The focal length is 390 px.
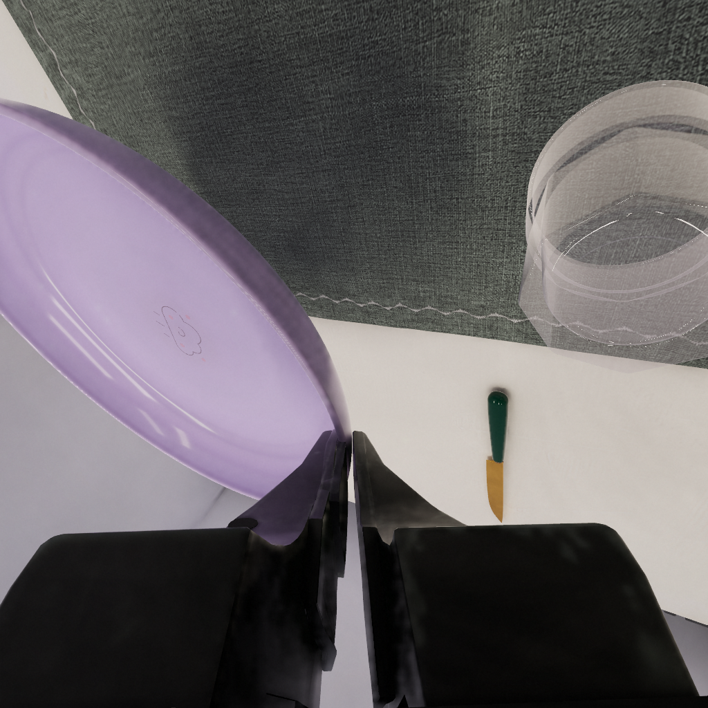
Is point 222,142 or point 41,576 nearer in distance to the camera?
point 41,576

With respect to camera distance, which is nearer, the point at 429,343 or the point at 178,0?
the point at 178,0

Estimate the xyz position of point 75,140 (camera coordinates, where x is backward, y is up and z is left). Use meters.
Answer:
(-0.088, 0.048, 0.062)

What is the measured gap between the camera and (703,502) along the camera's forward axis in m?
0.29

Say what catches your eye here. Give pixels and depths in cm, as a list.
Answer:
- knife (495, 501): 39.7 cm

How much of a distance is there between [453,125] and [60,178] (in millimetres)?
171

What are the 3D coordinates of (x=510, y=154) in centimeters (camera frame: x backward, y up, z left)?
(-19.2, 9.7, -7.6)

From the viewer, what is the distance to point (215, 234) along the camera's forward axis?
9.5cm

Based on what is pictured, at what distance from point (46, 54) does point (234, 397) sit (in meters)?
0.28

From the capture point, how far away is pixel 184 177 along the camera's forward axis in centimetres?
29.1

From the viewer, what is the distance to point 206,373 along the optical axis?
19.8 centimetres

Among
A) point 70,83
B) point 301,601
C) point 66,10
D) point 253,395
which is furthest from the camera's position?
point 70,83

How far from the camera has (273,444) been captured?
0.22m

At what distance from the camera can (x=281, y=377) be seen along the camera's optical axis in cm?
16.7

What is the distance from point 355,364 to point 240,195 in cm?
16.5

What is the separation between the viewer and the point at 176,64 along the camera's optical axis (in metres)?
0.23

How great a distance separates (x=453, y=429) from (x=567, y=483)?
10.4 centimetres

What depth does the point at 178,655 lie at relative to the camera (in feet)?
0.10
